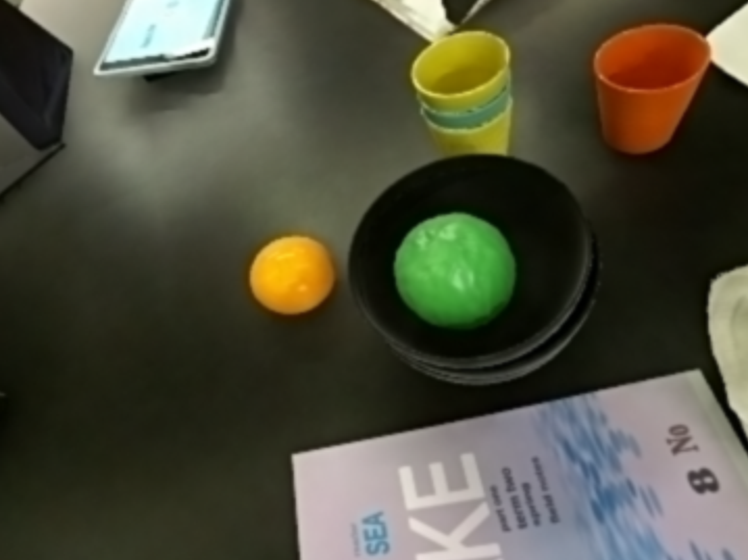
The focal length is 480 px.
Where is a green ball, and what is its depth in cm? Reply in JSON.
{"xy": [463, 284], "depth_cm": 30.1}
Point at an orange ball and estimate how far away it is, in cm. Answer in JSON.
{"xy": [292, 267], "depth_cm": 41.7}
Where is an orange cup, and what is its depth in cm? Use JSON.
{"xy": [632, 100], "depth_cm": 37.4}
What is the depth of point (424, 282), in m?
0.31
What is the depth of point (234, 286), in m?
0.51
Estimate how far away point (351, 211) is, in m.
0.51
